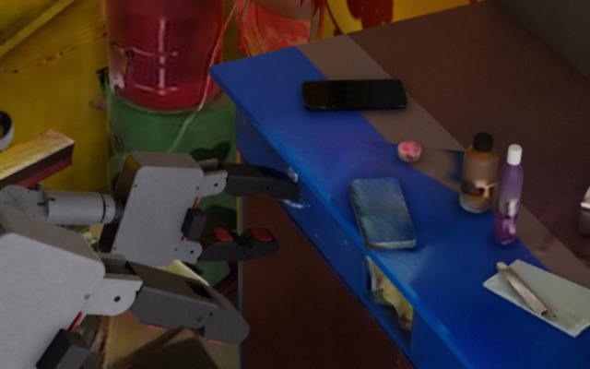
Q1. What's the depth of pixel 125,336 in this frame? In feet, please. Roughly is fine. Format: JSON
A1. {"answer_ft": 10}

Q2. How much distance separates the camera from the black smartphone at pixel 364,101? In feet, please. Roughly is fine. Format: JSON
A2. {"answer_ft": 8}

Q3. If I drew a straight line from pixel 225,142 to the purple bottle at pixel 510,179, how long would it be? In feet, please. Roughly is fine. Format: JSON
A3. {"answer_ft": 4}

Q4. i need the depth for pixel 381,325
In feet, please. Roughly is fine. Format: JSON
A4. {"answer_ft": 8}

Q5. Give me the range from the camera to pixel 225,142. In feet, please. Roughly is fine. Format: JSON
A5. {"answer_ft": 11}

